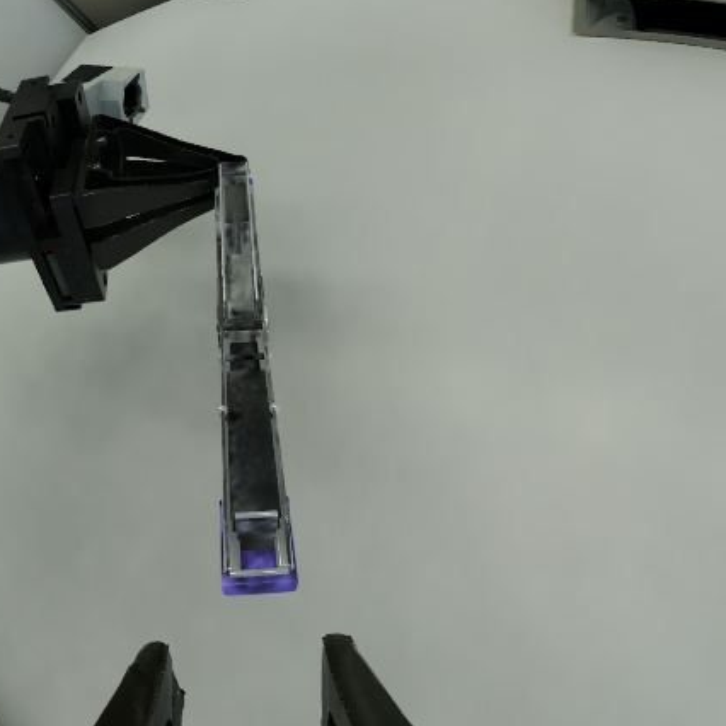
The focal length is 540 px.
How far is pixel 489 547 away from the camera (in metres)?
0.195

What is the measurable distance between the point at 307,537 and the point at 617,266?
179 millimetres

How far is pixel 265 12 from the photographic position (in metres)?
0.429

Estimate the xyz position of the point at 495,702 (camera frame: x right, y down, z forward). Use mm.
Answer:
(55, 122, 169)

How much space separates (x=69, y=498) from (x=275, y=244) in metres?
0.194

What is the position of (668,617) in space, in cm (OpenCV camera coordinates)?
(11.5, 8.8, 16.0)

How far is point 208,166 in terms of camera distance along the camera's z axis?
0.744ft

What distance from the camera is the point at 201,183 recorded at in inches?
8.37

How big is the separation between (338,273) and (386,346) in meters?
0.052

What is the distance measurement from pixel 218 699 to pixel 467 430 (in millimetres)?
160

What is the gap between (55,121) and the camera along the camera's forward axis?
18.1cm

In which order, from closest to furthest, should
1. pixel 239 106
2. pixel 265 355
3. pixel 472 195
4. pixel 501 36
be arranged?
pixel 265 355, pixel 472 195, pixel 501 36, pixel 239 106

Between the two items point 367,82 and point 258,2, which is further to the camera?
point 258,2

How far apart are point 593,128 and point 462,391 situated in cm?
15.9

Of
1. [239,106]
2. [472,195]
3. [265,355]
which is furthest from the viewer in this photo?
[239,106]

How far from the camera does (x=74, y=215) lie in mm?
185

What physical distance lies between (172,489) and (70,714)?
145 mm

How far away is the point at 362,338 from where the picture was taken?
252 millimetres

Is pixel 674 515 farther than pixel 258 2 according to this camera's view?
No

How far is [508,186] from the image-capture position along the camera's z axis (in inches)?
10.08

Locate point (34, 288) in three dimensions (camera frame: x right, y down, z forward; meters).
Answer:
(-0.269, -0.064, 0.384)

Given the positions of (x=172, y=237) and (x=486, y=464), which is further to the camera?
(x=172, y=237)

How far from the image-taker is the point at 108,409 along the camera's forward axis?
0.294 m
